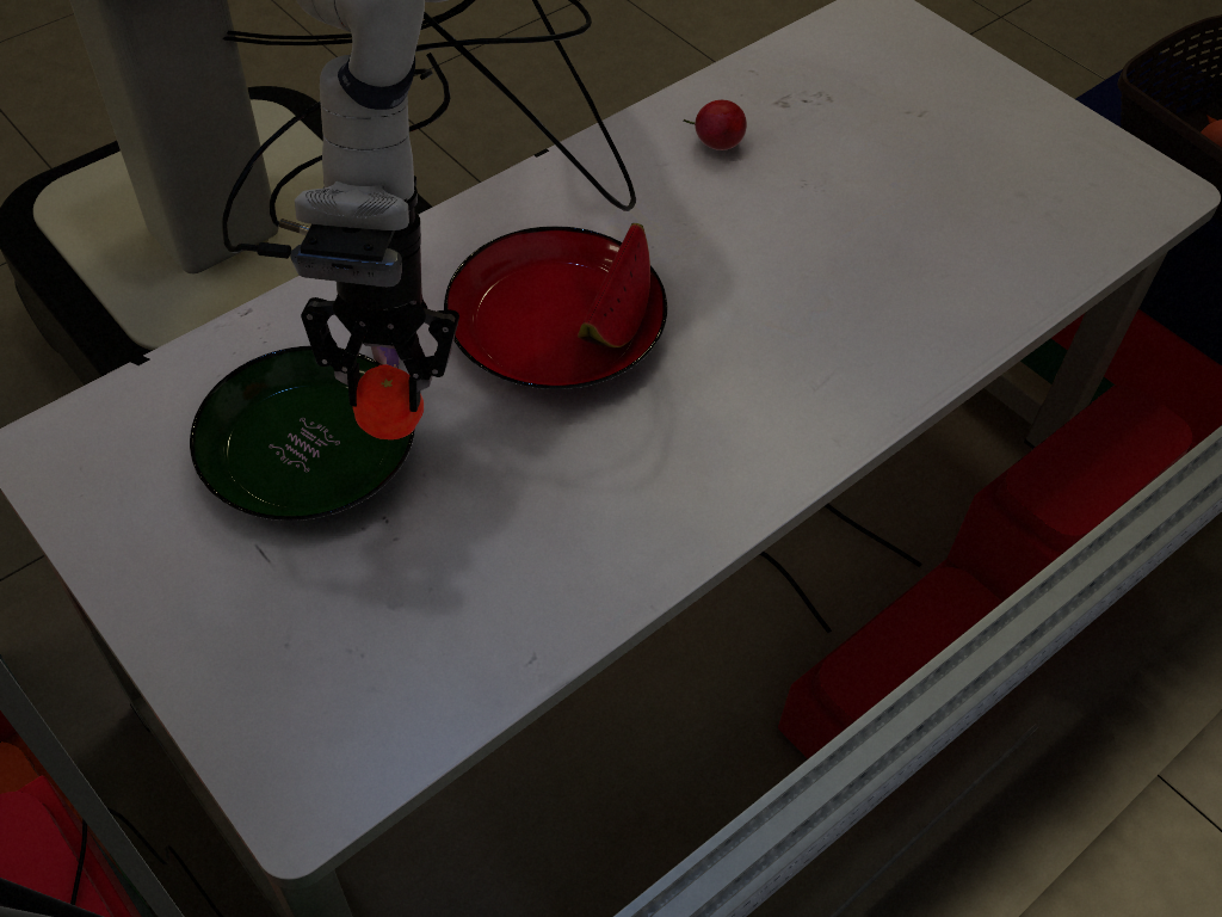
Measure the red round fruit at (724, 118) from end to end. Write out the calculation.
Actual size ≈ 6.1 cm
Edge pixels: (701, 140), (738, 106)
Apparent size = sqrt((738 - 701)^2 + (140 - 106)^2) = 50 px
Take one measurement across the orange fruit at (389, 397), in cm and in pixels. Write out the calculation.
Actual size ≈ 6.9 cm
Edge pixels: (383, 439), (395, 367)
Apparent size = sqrt((395 - 383)^2 + (439 - 367)^2) = 73 px
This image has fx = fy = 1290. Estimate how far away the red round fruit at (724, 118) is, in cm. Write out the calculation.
Distance from the camera = focal length * actual size / apparent size = 1290 * 6.1 / 50 = 157.4 cm
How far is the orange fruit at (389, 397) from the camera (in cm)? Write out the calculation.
Distance from the camera = focal length * actual size / apparent size = 1290 * 6.9 / 73 = 121.9 cm
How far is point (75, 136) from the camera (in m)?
2.44
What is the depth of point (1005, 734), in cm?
175.6
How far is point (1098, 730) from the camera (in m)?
1.76
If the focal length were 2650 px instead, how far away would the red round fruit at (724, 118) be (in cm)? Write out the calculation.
Distance from the camera = focal length * actual size / apparent size = 2650 * 6.1 / 50 = 323.3 cm
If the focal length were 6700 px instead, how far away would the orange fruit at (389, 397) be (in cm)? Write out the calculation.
Distance from the camera = focal length * actual size / apparent size = 6700 * 6.9 / 73 = 633.3 cm
